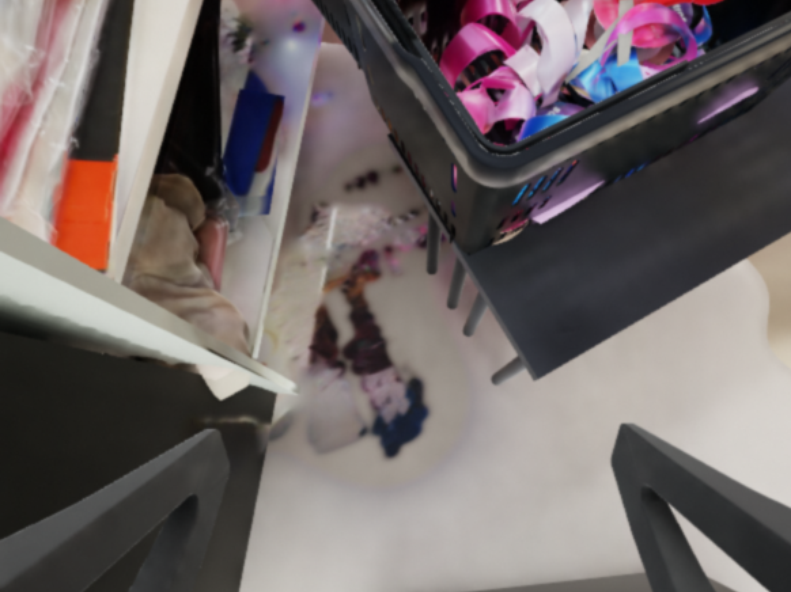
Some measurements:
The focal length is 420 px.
For a straight-on approach to the loose white ribbon at [553, 31], shift the end effector 13.1 centimetres right and 13.1 centimetres up.
The alignment correction needed for point [523, 143] in the gripper frame is 6.1 centimetres right and 5.3 centimetres up.
In the left-right direction, point [634, 167] is displaced from the claw by 22.5 centimetres right.
Judging by eye, point [634, 167] is 44.3 centimetres from the camera.
